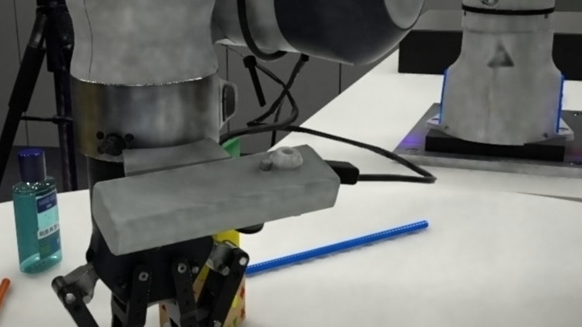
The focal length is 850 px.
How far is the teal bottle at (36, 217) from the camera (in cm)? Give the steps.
Actual span ≈ 8.7 cm
Endpoints: (33, 182), (41, 273)
Apparent span = √((41 − 33)² + (273 − 182)²) = 91 px
Distance = focal length × actual span ÷ apparent span = 850 × 8.7 ÷ 91 = 81.3 cm
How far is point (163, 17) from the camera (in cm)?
46.5
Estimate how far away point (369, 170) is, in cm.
110.2
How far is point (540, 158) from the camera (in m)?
1.078
